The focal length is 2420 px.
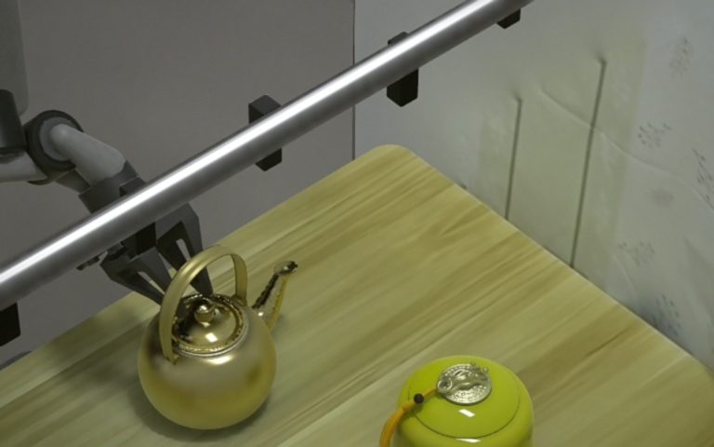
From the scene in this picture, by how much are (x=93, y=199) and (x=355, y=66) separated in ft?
2.869

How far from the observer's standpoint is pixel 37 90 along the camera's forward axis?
12.307 feet

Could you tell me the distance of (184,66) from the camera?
379.7 cm

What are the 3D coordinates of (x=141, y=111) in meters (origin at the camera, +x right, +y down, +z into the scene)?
(-0.330, -0.172, 3.719)

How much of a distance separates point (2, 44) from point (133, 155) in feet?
4.370

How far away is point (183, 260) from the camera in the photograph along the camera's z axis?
2.252 meters

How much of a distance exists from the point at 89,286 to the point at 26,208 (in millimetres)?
192

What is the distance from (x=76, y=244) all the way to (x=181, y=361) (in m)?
0.972

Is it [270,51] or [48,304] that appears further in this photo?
[270,51]

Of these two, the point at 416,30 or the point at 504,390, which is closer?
the point at 416,30

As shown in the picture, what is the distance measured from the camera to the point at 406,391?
2.198m

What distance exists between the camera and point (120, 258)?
2195 millimetres

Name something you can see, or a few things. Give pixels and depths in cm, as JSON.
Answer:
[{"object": "brass teapot", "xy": [214, 384], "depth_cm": 221.4}, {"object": "yellow tea caddy lid", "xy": [474, 400], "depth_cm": 216.3}]

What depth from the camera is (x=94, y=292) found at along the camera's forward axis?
11.270 feet

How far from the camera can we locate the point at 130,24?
12.698ft

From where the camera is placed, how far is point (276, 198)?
3580mm

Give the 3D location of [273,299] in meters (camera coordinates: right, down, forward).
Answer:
(-0.079, 0.072, 2.309)

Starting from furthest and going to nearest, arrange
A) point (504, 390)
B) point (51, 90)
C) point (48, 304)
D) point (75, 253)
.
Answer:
point (51, 90)
point (48, 304)
point (504, 390)
point (75, 253)
